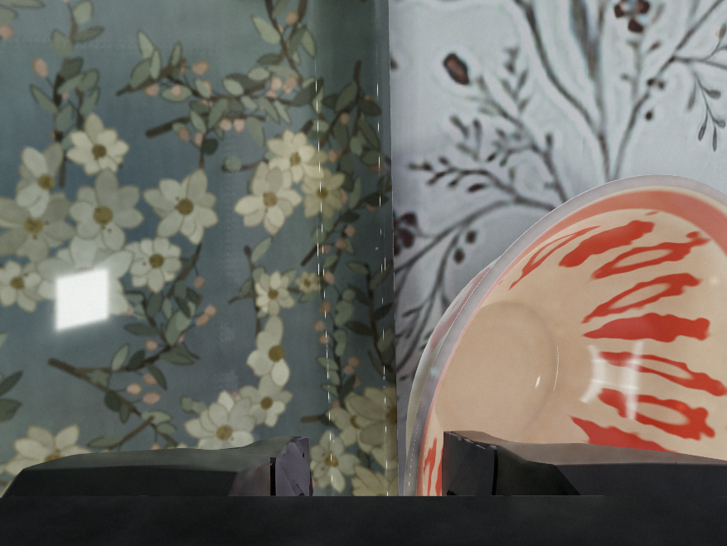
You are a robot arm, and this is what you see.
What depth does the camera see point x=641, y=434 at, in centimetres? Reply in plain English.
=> The camera sees point x=641, y=434 at a depth of 20.4 centimeters.
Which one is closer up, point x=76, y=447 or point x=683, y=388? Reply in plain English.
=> Of point x=76, y=447 and point x=683, y=388, the one in front from the camera's view is point x=76, y=447.
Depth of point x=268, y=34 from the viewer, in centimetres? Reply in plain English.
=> The scene depth at point x=268, y=34 is 16.0 centimeters.
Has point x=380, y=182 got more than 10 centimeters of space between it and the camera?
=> Yes
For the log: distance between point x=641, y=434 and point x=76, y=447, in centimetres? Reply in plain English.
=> distance from point x=641, y=434 to point x=76, y=447 is roughly 15.7 centimeters
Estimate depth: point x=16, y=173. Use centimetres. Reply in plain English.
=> The camera sees point x=16, y=173 at a depth of 14.0 centimeters.
